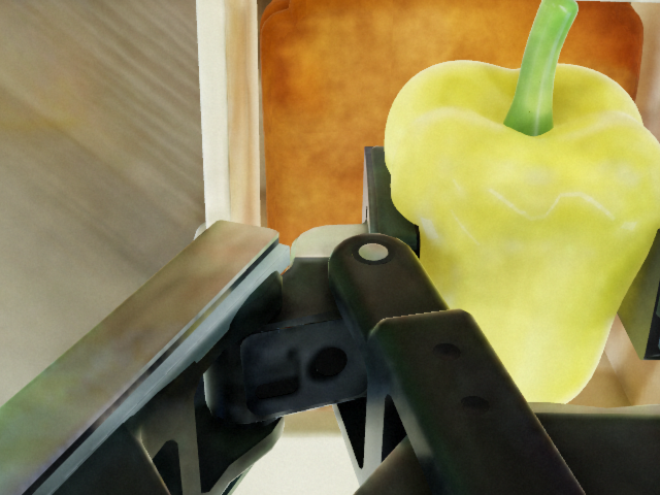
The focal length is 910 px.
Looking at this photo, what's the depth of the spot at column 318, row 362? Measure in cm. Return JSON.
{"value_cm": 12.4}
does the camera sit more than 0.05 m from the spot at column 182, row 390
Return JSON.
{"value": true}
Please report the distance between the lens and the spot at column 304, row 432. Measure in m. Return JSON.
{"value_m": 0.198}
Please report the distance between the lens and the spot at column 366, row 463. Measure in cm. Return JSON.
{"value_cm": 11.5}
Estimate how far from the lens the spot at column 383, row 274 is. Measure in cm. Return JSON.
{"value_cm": 12.0}
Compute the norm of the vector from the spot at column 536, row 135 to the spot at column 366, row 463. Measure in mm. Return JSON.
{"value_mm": 60}
